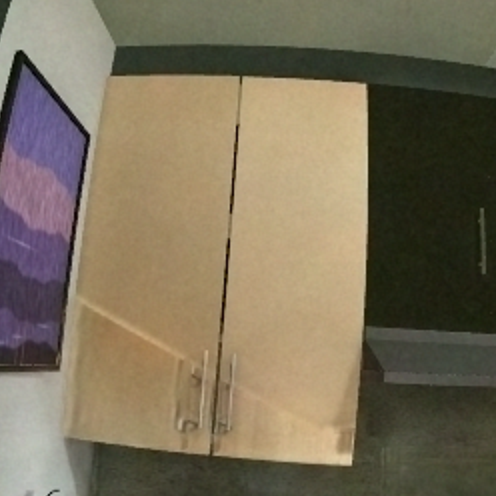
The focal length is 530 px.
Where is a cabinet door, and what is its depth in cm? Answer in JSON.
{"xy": [269, 303], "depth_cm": 150.9}
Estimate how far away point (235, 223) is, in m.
1.554
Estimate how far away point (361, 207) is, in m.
1.514
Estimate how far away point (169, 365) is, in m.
1.516
